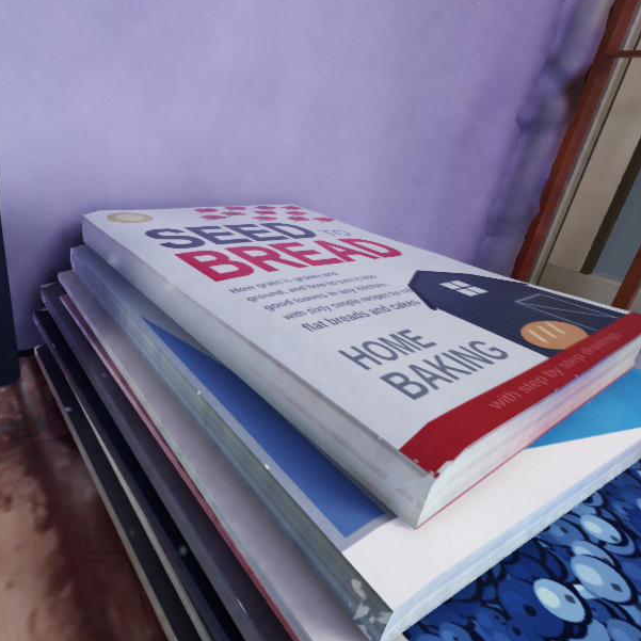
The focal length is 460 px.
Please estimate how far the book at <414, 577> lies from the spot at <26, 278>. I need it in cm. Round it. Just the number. 25
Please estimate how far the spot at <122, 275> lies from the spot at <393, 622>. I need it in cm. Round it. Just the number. 17
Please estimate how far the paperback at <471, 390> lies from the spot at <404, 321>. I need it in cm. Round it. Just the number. 4
